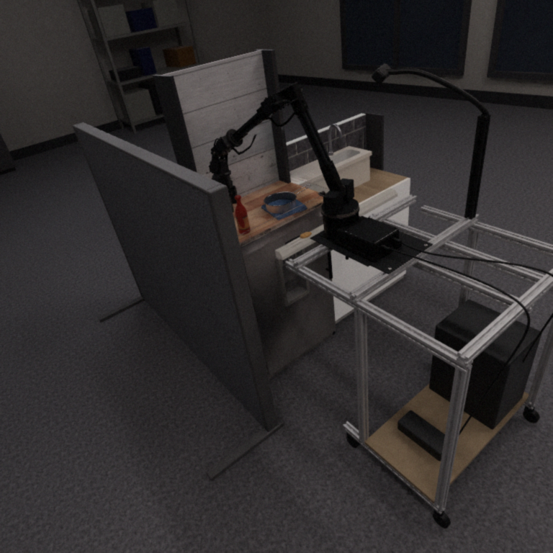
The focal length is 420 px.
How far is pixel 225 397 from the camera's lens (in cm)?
148.1

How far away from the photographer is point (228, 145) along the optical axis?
1.101 m

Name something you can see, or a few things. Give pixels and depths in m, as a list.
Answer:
- red sauce bottle (243, 222): 1.162 m
- silver pan (292, 194): 1.287 m

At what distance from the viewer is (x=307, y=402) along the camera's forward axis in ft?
4.647

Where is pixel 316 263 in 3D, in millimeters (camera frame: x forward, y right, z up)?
(1415, 135, 43)

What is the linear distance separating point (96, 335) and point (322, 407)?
107.7 centimetres

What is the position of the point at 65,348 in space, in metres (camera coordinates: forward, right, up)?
(1.825, -0.920, -0.312)

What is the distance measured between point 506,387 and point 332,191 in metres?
0.664

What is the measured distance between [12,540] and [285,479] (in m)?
0.780

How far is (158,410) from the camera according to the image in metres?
1.475

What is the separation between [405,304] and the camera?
5.764ft

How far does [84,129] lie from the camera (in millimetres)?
1493

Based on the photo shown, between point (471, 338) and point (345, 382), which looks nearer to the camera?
point (471, 338)

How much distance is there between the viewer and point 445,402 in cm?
124.2

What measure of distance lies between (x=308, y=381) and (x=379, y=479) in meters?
0.410

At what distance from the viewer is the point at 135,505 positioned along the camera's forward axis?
47.52 inches

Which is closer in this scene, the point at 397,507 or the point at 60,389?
the point at 397,507
